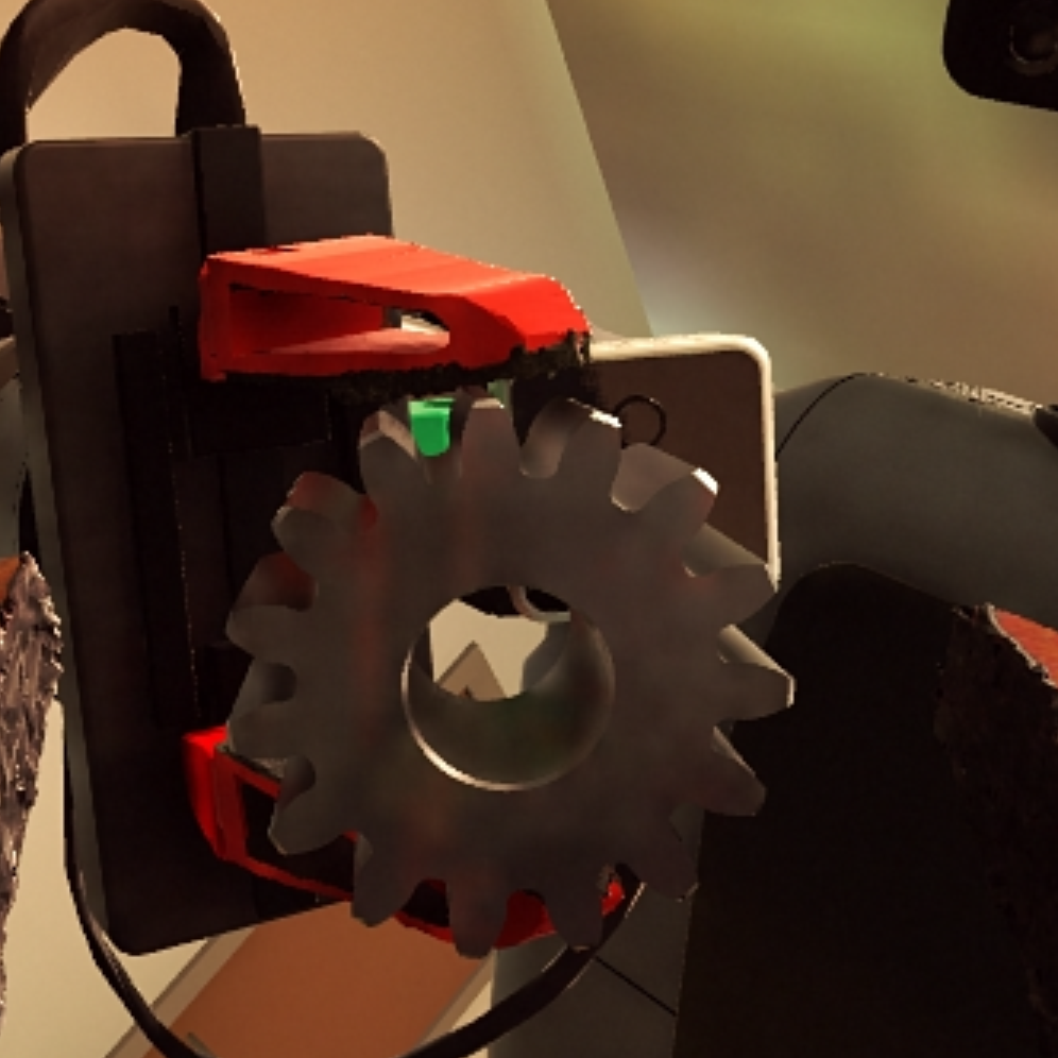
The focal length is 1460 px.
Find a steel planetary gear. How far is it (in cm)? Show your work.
Location: (632, 760)
Endpoints: (258, 563), (764, 798)
Size in pixels = √((764 − 258)² + (798 − 563)²) = 558 px
True size ≈ 4.4 cm
Distance from the camera = focal length × true size ÷ size in pixels = 1460 × 4.4 ÷ 558 = 11.5 cm
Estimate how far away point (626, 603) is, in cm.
10.7
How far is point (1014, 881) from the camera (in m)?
0.092
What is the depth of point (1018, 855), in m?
0.092
